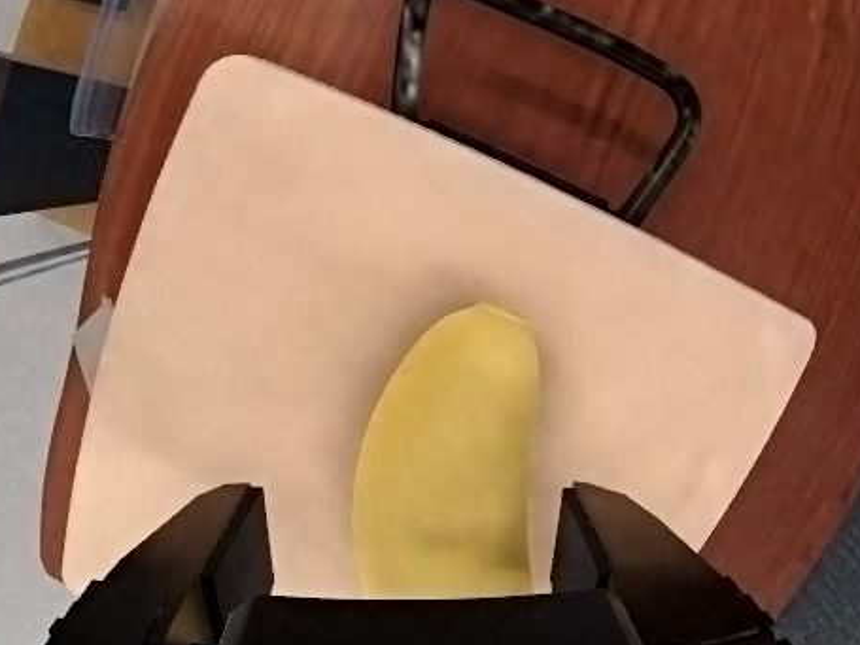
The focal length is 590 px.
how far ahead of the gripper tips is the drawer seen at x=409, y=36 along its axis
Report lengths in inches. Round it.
3

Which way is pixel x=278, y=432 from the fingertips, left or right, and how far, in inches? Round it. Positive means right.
-1

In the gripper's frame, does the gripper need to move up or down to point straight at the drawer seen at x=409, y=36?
up

